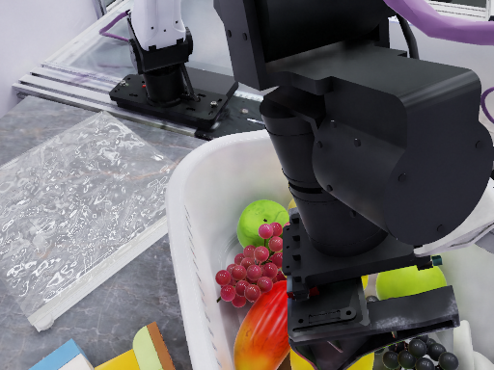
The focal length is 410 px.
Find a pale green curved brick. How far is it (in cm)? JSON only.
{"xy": [141, 343], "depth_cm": 40.7}
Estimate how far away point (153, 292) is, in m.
0.478
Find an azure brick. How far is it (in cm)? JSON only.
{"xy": [45, 364], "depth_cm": 39.6}
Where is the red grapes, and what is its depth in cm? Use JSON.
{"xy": [247, 286], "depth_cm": 41.5}
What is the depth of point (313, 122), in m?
0.196
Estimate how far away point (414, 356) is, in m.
0.374
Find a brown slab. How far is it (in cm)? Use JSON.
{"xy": [164, 357], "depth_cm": 39.7}
